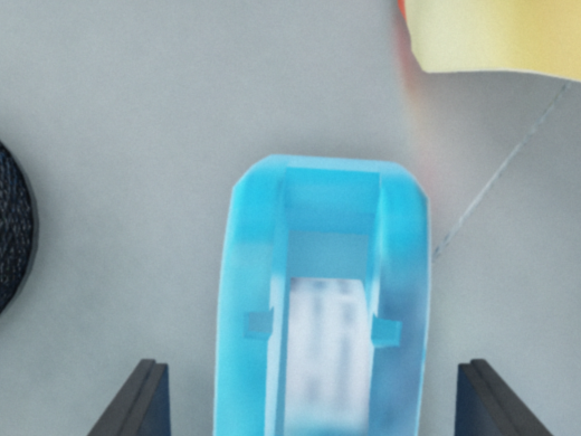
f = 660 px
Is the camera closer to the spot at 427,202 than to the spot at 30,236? Yes
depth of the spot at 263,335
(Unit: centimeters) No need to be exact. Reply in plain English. Measured from the camera, the spot at 263,335 is 15 cm away.
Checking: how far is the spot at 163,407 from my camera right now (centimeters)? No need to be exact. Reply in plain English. Looking through the camera, the spot at 163,407 is about 16 cm away.
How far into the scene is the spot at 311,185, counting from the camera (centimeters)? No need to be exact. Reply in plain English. The spot at 311,185 sits 16 cm from the camera.
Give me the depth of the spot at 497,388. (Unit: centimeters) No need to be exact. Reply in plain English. The picture puts the spot at 497,388 at a depth of 15 cm.
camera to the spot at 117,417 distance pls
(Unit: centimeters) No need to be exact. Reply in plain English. The range from the camera to the spot at 117,417 is 13 cm.
